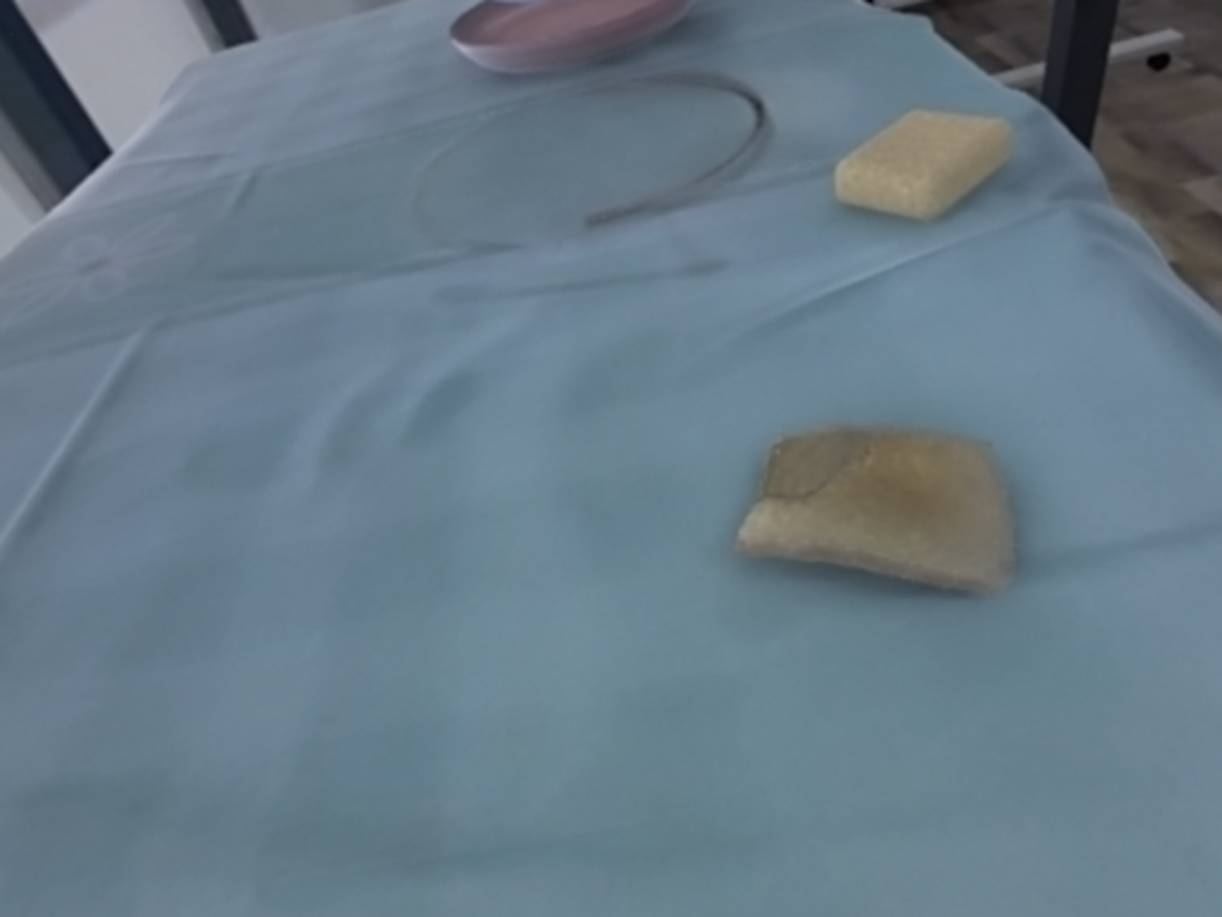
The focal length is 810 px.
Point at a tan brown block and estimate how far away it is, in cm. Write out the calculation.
Location: (955, 503)
Edges: (762, 481), (1015, 522)
Apparent span = sqrt((1015 - 762)^2 + (522 - 481)^2) = 256 px
Physical span ≈ 8.6 cm
Distance = focal length * physical span / apparent span = 810 * 8.6 / 256 = 27.2 cm
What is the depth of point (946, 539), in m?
0.259
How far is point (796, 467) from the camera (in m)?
0.293
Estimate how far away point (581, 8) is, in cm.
83.5
